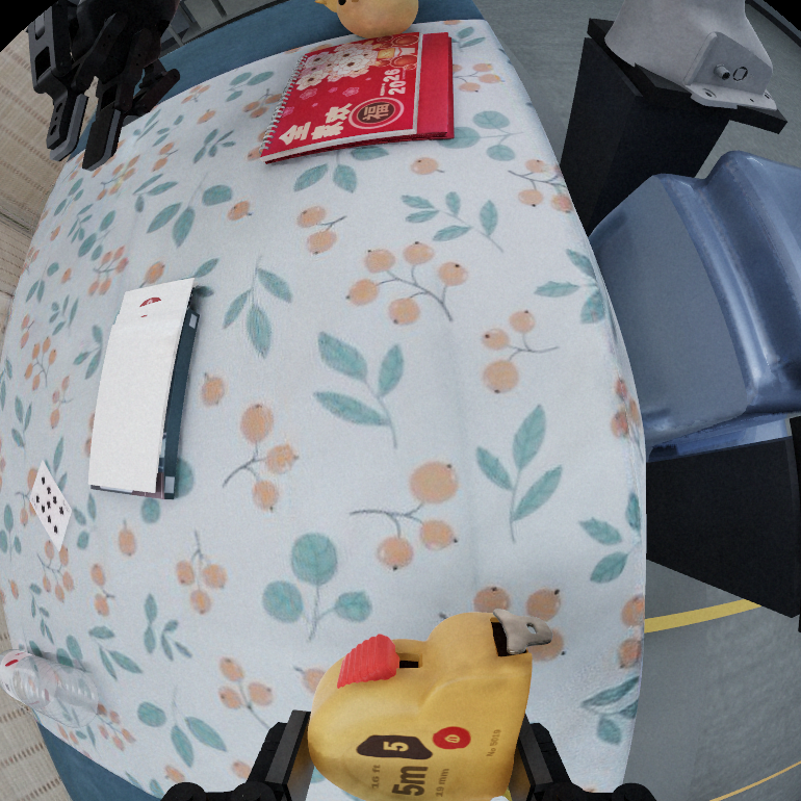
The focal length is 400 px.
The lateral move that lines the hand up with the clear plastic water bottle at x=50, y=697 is 33 cm left.
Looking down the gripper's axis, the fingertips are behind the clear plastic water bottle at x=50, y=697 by 8 cm.
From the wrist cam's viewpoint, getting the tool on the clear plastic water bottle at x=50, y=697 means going down.
